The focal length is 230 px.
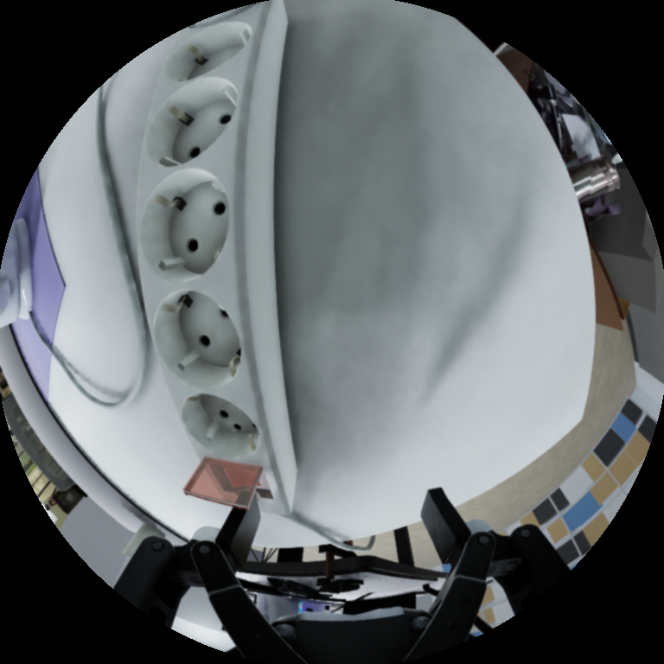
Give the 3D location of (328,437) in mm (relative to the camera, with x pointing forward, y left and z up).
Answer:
(142, 2, -69)

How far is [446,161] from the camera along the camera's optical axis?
8.4 cm

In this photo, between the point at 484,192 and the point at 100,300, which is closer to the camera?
the point at 484,192

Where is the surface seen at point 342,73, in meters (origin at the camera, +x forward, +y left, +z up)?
(0.066, -0.006, 0.133)

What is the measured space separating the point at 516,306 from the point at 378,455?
135 mm

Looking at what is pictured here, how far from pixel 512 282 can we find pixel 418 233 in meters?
0.066

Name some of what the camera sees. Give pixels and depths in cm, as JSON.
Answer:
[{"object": "white extension cord", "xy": [232, 342], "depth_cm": 9.3}, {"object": "kettle cable", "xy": [127, 272], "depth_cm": 9.9}, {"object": "extension cord cable", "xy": [370, 545], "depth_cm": 24.2}]

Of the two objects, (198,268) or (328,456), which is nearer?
(198,268)

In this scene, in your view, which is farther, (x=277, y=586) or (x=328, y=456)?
(x=277, y=586)

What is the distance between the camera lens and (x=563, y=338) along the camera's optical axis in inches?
4.53

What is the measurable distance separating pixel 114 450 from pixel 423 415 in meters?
0.355

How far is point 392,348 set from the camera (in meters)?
0.119

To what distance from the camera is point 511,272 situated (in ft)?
0.334

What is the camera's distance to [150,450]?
0.539ft

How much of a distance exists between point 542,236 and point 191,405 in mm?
220

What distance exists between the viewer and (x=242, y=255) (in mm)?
65

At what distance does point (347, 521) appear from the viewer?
19.2 cm

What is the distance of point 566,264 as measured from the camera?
0.096m
